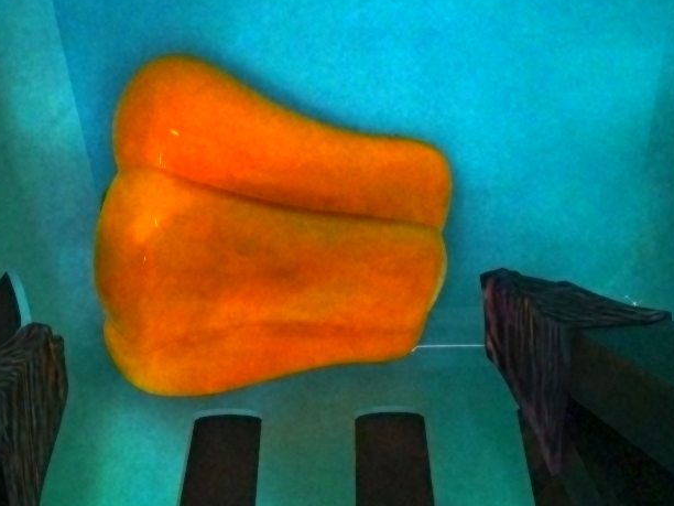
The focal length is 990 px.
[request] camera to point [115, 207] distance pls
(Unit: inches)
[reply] Maybe 6.0 in.
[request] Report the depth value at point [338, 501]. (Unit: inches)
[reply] About 6.7 in from the camera.
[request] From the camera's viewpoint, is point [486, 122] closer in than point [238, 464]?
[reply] yes
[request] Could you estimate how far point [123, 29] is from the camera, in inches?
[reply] The camera is 6.2 in from point [123, 29].
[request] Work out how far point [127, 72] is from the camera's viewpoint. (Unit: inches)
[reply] Roughly 6.4 in from the viewpoint.
